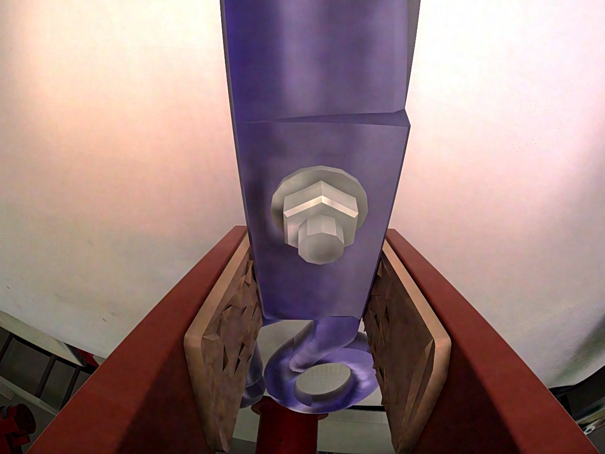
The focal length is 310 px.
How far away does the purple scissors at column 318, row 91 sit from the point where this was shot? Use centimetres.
3.4 cm

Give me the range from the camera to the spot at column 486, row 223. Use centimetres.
12.7 cm

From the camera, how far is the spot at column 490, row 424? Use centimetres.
1.9 cm

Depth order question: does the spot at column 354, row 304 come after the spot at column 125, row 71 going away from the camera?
no

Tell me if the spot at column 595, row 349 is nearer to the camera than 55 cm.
yes

